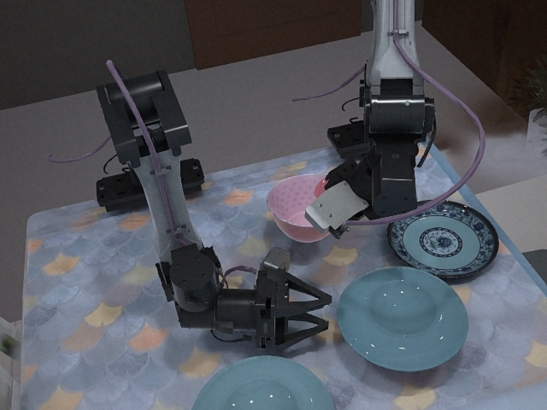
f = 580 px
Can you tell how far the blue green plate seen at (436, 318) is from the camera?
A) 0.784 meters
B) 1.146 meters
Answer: A
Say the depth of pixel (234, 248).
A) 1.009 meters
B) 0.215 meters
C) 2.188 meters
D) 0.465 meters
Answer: A
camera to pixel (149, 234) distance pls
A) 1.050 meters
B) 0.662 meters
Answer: A
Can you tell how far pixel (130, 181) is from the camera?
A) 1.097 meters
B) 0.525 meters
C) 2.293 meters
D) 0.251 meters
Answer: A
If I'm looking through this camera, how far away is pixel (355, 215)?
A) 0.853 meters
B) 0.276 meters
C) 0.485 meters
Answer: A
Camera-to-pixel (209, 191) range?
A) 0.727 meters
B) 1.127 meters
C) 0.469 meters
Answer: B
